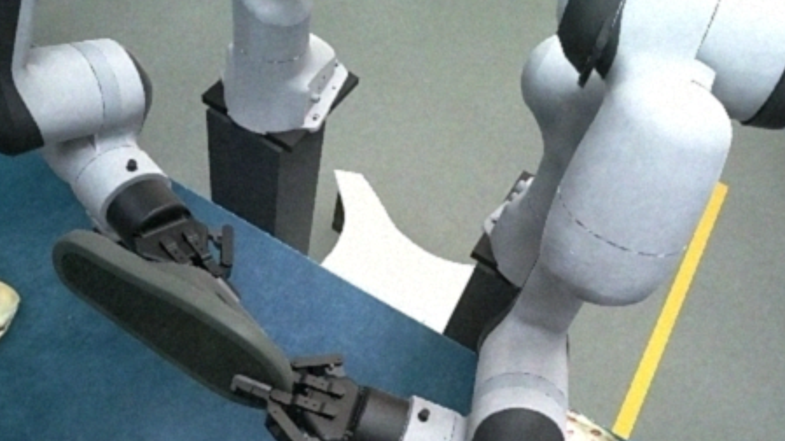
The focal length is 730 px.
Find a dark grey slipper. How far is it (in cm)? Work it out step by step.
Pixel: (186, 322)
Edges: (69, 232), (291, 391)
Apparent span = √((291 - 69)² + (391 - 232)²) = 273 px
Physical span ≈ 26.5 cm
Depth = focal length × physical span / apparent span = 730 × 26.5 / 273 = 70.9 cm
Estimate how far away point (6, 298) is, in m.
0.92
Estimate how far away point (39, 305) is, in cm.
93.9
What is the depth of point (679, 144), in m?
0.50
